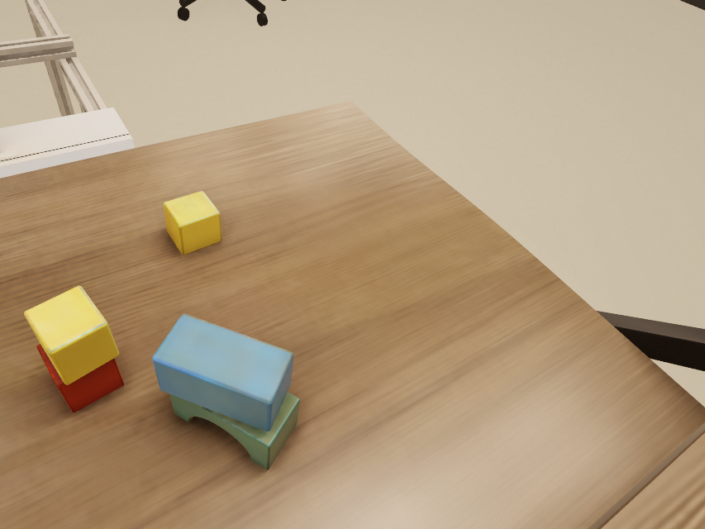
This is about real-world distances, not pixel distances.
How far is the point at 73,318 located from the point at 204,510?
0.368 ft

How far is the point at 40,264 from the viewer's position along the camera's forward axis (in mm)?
322

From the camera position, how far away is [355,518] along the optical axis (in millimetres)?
245

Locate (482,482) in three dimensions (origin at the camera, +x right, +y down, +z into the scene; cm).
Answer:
(6.9, 11.6, 26.8)

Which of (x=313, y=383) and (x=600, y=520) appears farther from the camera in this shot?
(x=313, y=383)

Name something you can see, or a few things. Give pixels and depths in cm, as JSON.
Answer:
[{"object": "green block", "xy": [261, 454], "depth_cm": 24.2}, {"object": "blue bar", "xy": [257, 399], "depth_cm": 21.7}, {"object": "yellow cube", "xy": [202, 217], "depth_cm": 33.4}]

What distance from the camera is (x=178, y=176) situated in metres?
0.403

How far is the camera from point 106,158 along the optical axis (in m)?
0.406

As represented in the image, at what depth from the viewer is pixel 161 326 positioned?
30.3 cm

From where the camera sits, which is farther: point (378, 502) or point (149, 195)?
point (149, 195)

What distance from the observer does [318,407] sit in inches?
11.11

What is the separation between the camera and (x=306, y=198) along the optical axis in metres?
0.407

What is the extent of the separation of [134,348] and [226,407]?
0.307 feet

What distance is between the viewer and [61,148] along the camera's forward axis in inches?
16.84

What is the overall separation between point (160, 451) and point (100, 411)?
0.042 meters

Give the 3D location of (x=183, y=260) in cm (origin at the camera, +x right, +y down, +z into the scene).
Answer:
(-11.9, -0.3, 34.2)

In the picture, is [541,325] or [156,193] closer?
[541,325]

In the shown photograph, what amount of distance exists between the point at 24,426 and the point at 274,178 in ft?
0.836
